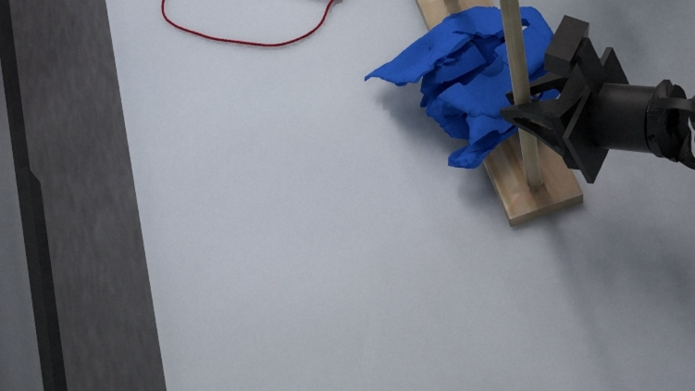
Is point (123, 69) at less than 3000mm from the camera?
Yes.
Need the farther of point (269, 308) and point (317, 16) from the camera.
Point (317, 16).
how far away is point (665, 279) from the camera in this shot
In millimetres, please.
Approximately 1076mm.
Please report the distance between the lens and point (456, 104). In millimetres, please.
Approximately 1098mm.
what depth is point (366, 69) at
In millimetres, please.
Approximately 1268mm.
I want to know how far point (269, 308) is from point (317, 16). In millimetres, please.
Approximately 375mm.
Need depth of point (543, 352) from the camera. In millimetres, please.
Approximately 1062mm.
What is the Euclidean distance between point (665, 279) and point (543, 352)? In millimetres, please.
Approximately 140mm.
